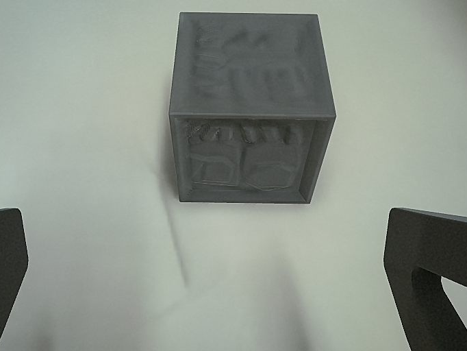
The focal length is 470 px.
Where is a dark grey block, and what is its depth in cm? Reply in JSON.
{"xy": [277, 97], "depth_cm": 15.4}
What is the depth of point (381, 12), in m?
0.269
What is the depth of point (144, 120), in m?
0.216
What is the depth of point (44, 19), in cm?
26.1
